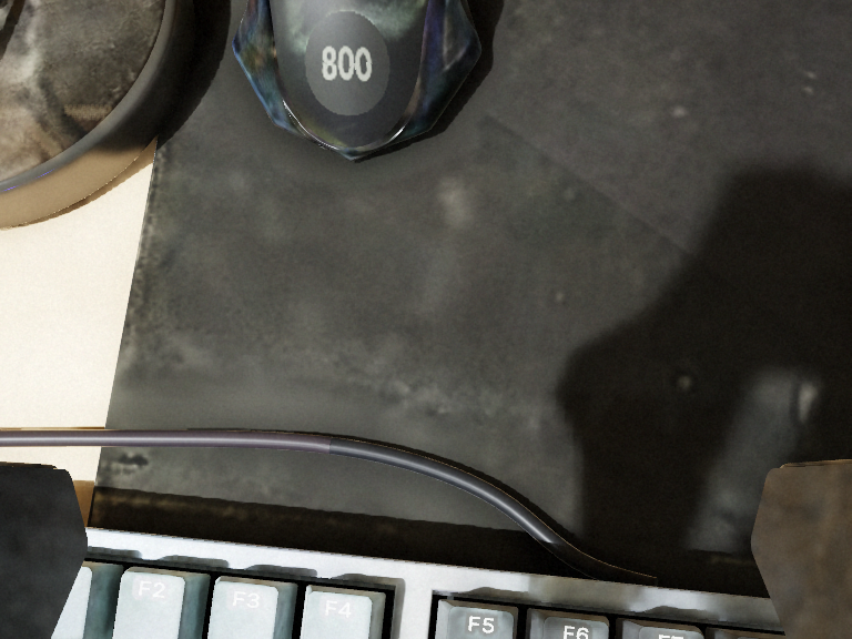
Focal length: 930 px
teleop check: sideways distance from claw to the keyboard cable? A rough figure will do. Left 8 centimeters.
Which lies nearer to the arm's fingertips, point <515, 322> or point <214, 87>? Point <515, 322>.
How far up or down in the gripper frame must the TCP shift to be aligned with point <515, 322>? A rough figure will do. Down 6 centimeters.
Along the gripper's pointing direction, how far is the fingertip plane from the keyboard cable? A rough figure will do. About 11 centimeters.
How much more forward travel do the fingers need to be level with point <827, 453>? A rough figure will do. About 11 centimeters.
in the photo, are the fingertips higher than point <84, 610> Yes.
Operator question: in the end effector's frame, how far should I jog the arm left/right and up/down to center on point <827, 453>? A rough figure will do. Right 10 centimeters, then down 8 centimeters.
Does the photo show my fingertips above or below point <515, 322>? Below.
